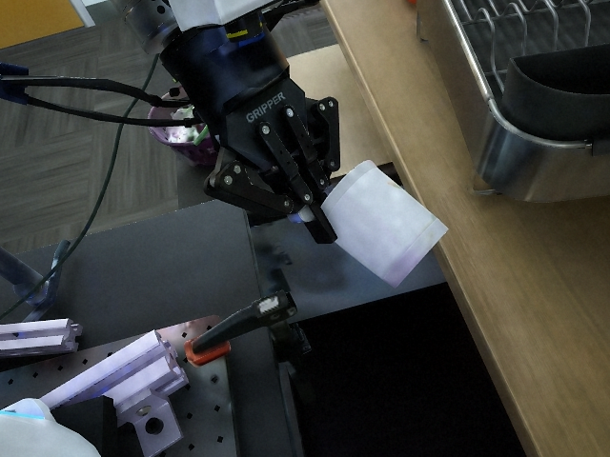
A straight line from the point at x=47, y=436 to the dish rack at x=509, y=149 would be 38.6 cm long.
A straight line from the container at x=200, y=143 to the white mug at x=404, y=239 would be 48.2 cm long.
A straight line from the point at x=242, y=151 to the point at x=333, y=410 would be 91.7 cm long.
